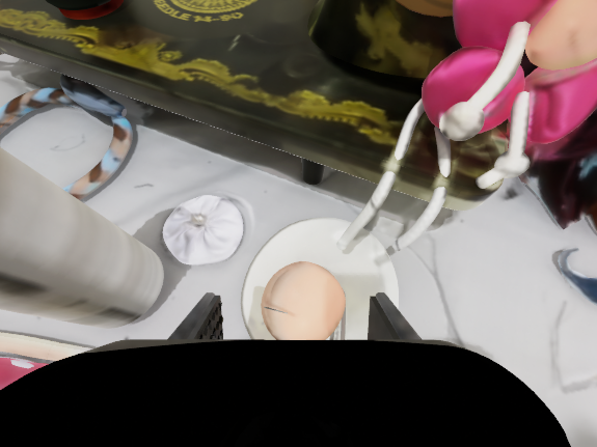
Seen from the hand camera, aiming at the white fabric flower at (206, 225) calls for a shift up.
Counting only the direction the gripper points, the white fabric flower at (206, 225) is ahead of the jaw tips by 74 mm.
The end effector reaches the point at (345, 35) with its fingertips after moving 24 mm to the right, 124 mm up and 55 mm forward.
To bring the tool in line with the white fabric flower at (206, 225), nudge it left.
